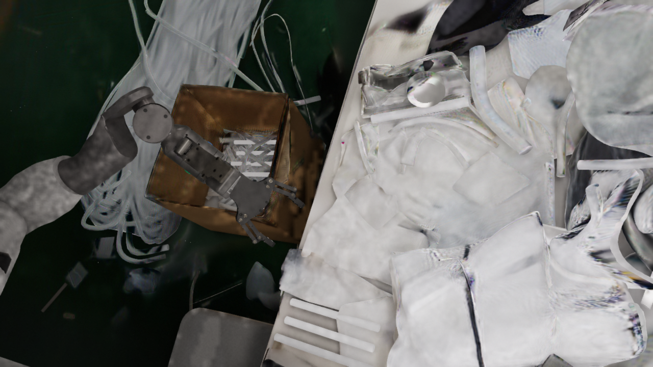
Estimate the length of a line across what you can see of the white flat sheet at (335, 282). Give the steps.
Real span ≈ 8.1 cm
Edge pixels: (326, 306), (342, 268)
Span in the image = √((342 - 326)² + (306 - 268)²) = 41 px
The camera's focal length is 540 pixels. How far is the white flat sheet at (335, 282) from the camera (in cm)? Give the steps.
Distance = focal length × real span / span in the image = 540 × 8.1 / 41 = 106.7 cm
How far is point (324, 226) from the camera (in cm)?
111.9
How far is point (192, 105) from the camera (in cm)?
179.1
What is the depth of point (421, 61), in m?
1.103
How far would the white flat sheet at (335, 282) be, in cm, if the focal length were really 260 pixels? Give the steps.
Distance = focal length × real span / span in the image = 260 × 8.1 / 41 = 51.4 cm
